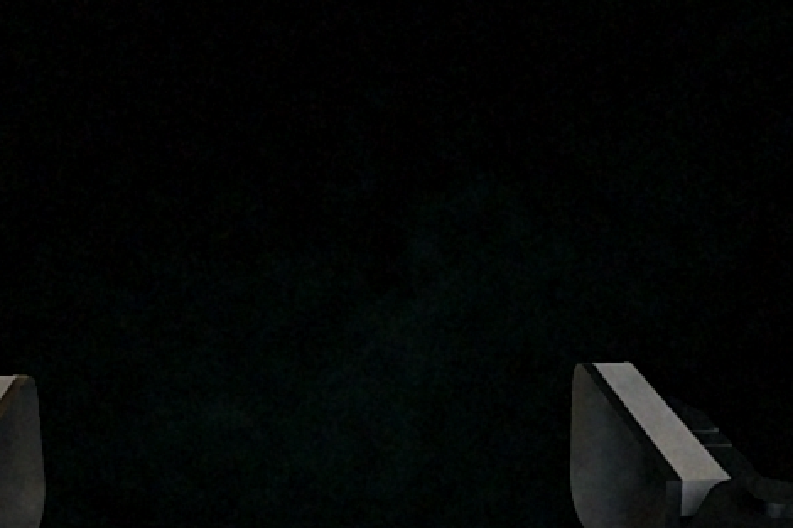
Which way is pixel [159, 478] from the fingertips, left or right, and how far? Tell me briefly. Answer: 0.034 metres left to line up with pixel [159, 478].
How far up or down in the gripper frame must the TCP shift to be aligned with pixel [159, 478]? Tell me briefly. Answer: A correction of 0.057 metres down.
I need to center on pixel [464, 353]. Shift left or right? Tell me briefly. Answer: right
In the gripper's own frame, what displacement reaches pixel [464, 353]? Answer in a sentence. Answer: The gripper should go 0.037 metres right, 0.021 metres down and 0.088 metres forward.
